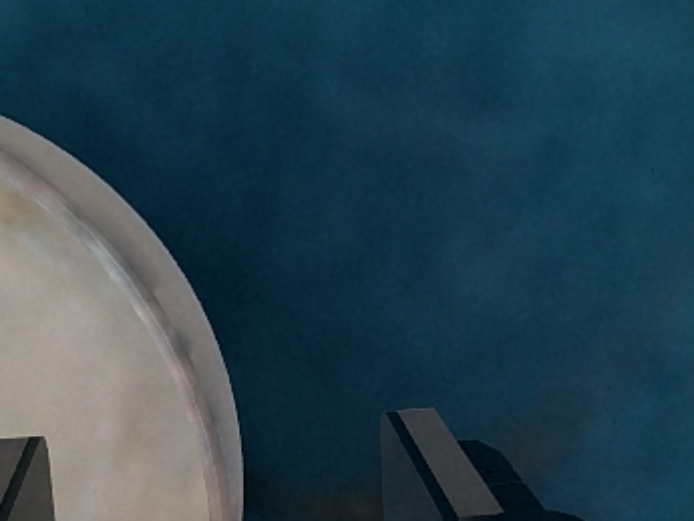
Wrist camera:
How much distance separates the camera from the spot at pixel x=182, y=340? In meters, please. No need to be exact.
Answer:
0.14 m.
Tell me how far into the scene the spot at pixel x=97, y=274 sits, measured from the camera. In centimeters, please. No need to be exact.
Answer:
19 cm.
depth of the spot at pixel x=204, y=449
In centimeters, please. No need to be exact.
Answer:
14 cm.
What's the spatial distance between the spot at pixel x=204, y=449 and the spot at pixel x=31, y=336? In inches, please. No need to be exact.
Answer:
3 in.
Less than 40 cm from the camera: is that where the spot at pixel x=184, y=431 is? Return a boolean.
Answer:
True
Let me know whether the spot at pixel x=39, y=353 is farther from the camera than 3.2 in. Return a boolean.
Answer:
True
